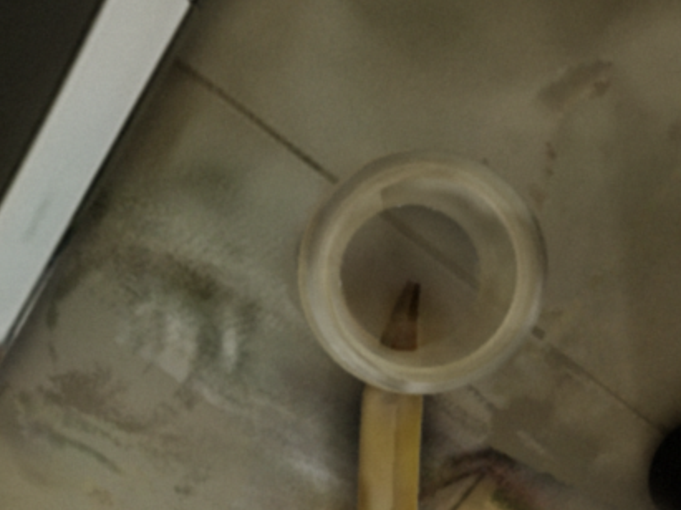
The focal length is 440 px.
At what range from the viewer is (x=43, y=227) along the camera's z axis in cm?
24.1

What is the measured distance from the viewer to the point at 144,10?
0.229 metres

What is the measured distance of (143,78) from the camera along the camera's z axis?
24.9cm

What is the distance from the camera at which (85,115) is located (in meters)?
0.229

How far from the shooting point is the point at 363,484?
8.57 inches

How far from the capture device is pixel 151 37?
24.0 cm

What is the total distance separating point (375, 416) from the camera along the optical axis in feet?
0.710

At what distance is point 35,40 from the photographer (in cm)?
19.3

